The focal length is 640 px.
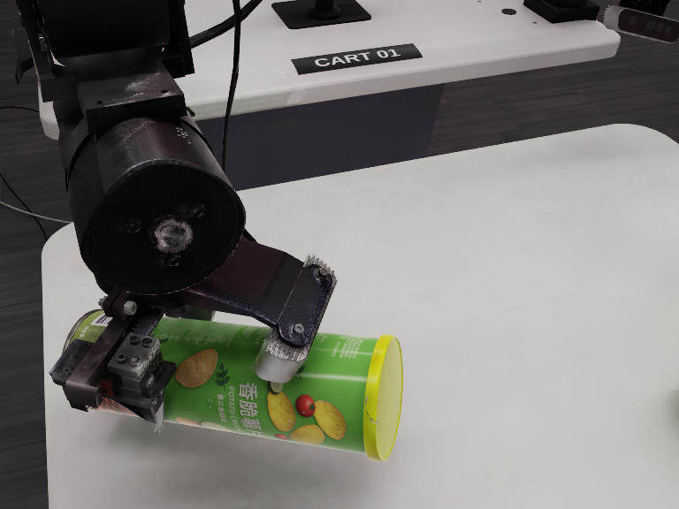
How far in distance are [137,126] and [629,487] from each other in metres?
0.398

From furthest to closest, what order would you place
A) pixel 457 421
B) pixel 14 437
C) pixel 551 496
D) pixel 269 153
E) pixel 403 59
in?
pixel 14 437, pixel 269 153, pixel 403 59, pixel 457 421, pixel 551 496

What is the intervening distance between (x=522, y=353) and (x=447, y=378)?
0.069m

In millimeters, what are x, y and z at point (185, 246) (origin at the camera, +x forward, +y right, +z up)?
(247, -60, 3)

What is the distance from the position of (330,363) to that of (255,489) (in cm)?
12.8

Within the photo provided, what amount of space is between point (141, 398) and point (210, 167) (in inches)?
5.59

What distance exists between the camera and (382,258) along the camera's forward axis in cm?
60.3

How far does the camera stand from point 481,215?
66.0 cm

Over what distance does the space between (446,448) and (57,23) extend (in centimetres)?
36.4

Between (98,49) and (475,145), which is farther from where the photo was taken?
(475,145)

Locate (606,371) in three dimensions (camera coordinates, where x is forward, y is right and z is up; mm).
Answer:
(517, 210, -92)

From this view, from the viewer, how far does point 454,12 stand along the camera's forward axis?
0.832 meters

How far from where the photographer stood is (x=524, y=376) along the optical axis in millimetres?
508

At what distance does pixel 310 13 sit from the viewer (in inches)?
31.26

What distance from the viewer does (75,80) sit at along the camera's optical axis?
0.257m

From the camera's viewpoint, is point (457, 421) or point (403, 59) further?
point (403, 59)

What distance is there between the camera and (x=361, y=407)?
0.344 m

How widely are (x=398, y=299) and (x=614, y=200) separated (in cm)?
28.6

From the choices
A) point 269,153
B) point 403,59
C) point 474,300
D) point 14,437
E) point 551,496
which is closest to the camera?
point 551,496

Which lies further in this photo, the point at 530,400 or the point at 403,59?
the point at 403,59

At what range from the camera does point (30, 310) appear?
1.405m

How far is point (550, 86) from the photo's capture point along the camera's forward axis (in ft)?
7.636

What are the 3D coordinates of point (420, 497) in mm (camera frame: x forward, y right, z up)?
(428, 53, -161)
